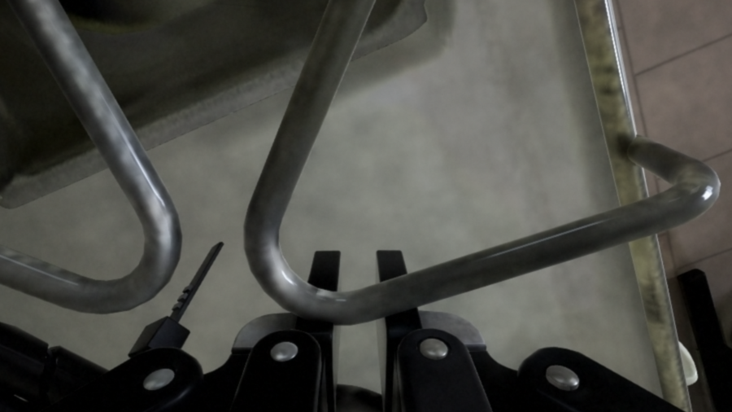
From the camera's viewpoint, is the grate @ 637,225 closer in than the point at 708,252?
yes

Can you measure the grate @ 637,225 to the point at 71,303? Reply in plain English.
It comes to 10.6 cm.

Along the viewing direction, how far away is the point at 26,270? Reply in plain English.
7.6 cm.

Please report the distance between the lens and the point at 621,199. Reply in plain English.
Roughly 11.0 cm.

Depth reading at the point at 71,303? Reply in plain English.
That's 7.7 cm.

